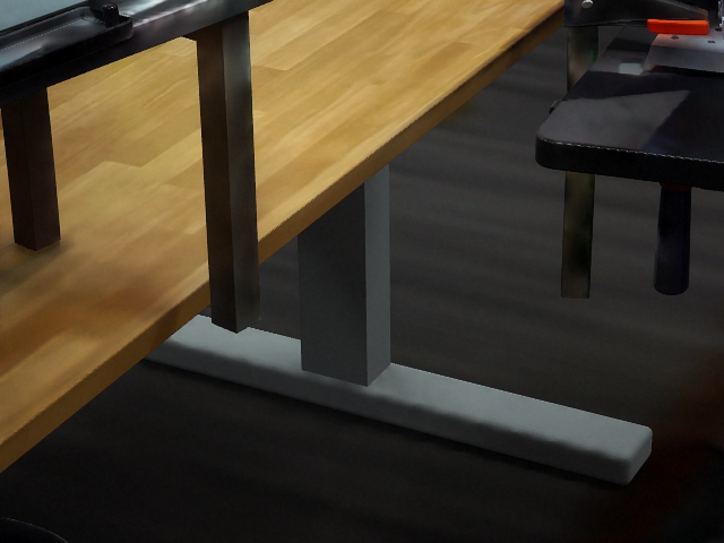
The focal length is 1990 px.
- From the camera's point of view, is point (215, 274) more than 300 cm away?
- No.
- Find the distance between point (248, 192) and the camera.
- ~103.7 cm.
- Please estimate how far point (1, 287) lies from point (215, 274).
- ~13.9 cm.
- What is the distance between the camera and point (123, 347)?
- ~105.6 cm.
